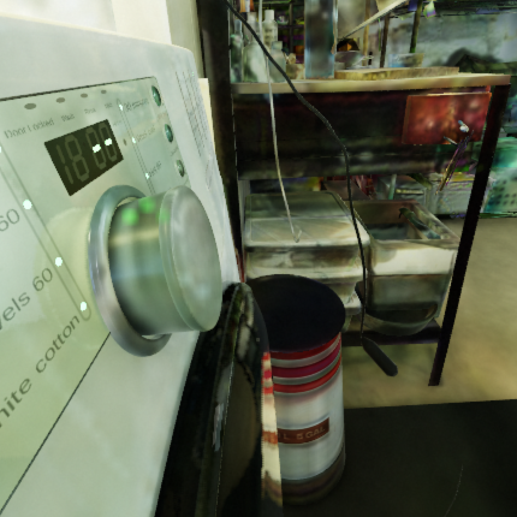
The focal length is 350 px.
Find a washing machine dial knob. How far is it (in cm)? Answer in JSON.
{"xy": [183, 275], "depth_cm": 10.2}
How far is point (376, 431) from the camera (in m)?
1.004
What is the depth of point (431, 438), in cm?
97.5
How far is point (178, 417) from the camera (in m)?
0.141
